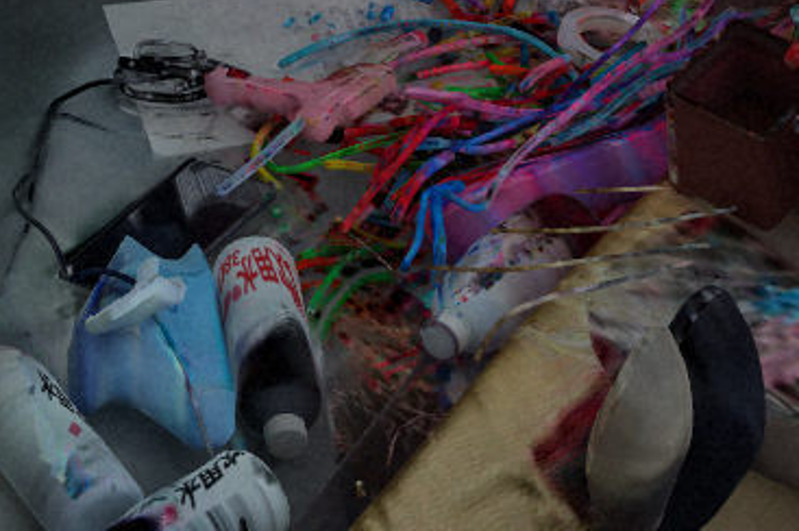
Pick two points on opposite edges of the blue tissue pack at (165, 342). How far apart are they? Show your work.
Physical size ≈ 10.1 cm
Edges: (70, 342), (228, 342)
Apparent size = 228 - 70 = 158 px
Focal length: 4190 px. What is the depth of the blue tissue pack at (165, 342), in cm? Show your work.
Distance = focal length * physical size / apparent size = 4190 * 10.1 / 158 = 267.8 cm
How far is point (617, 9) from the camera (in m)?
2.993
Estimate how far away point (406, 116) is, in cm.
283.1
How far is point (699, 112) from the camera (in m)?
2.611
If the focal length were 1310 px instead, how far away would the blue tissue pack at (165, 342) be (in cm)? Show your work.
Distance = focal length * physical size / apparent size = 1310 * 10.1 / 158 = 83.7 cm
